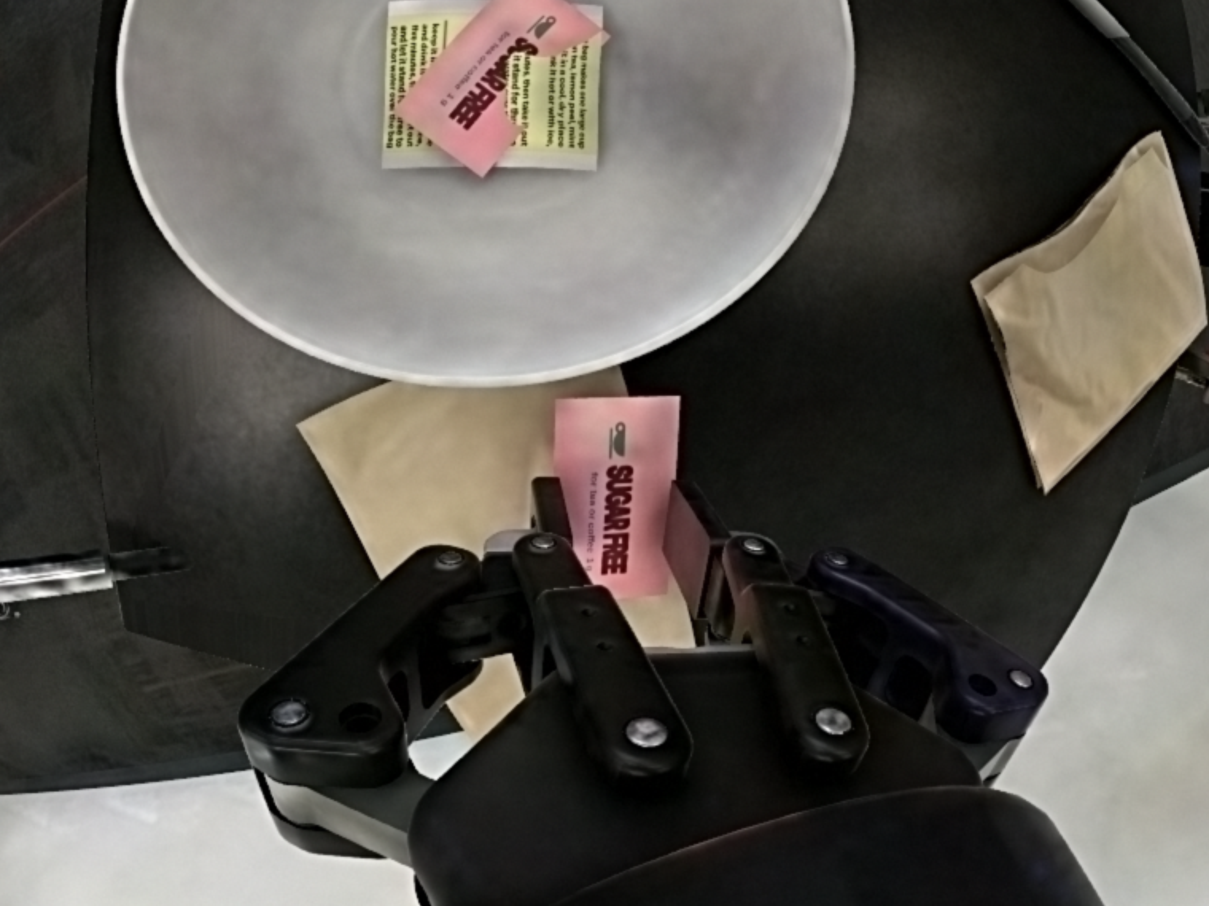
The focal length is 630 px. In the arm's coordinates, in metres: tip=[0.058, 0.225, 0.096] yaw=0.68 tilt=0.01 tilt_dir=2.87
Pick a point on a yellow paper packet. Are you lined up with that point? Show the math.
Yellow paper packet: at (540, 104)
Going straight down, the gripper lands at: (593, 455)
Offset right in the picture ≈ -0.021 m
Offset up in the picture ≈ 0.112 m
Picture right, in the arm's axes = (cos(yaw), sin(yaw)) = (cos(0.68), sin(0.68)) = (0.778, 0.629)
Picture up, in the arm's axes = (-sin(yaw), cos(yaw)) = (-0.629, 0.778)
Move = offset right · picture right + offset up · picture up = -0.021 · (0.778, 0.629) + 0.112 · (-0.629, 0.778) = (-0.087, 0.074) m
Target = tip + move = (0.058, 0.225) + (-0.087, 0.074) = (-0.029, 0.299) m
Length of the move = √((-0.087)² + 0.074²) = 0.114 m
Lined up (within 0.02 m)? 0.114 ≥ 0.02, so no
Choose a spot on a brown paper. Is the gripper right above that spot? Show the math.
Brown paper: at (1057, 321)
Going straight down, the gripper lands at: (593, 455)
Offset right in the picture ≈ 0.196 m
Offset up in the picture ≈ 0.072 m
Picture right, in the arm's axes = (cos(yaw), sin(yaw)) = (cos(0.68), sin(0.68)) = (0.778, 0.629)
Picture up, in the arm's axes = (-sin(yaw), cos(yaw)) = (-0.629, 0.778)
Move = offset right · picture right + offset up · picture up = 0.196 · (0.778, 0.629) + 0.072 · (-0.629, 0.778) = (0.107, 0.179) m
Target = tip + move = (0.058, 0.225) + (0.107, 0.179) = (0.165, 0.404) m
Length of the move = √(0.107² + 0.179²) = 0.209 m
Lined up (within 0.02 m)? 0.209 ≥ 0.02, so no
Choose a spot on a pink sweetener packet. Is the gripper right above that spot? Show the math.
Pink sweetener packet: at (471, 65)
Going straight down, the gripper lands at: (593, 455)
Offset right in the picture ≈ -0.041 m
Offset up in the picture ≈ 0.124 m
Picture right, in the arm's axes = (cos(yaw), sin(yaw)) = (cos(0.68), sin(0.68)) = (0.778, 0.629)
Picture up, in the arm's axes = (-sin(yaw), cos(yaw)) = (-0.629, 0.778)
Move = offset right · picture right + offset up · picture up = -0.041 · (0.778, 0.629) + 0.124 · (-0.629, 0.778) = (-0.110, 0.071) m
Target = tip + move = (0.058, 0.225) + (-0.110, 0.071) = (-0.052, 0.296) m
Length of the move = √((-0.110)² + 0.071²) = 0.131 m
Lined up (within 0.02 m)? 0.131 ≥ 0.02, so no
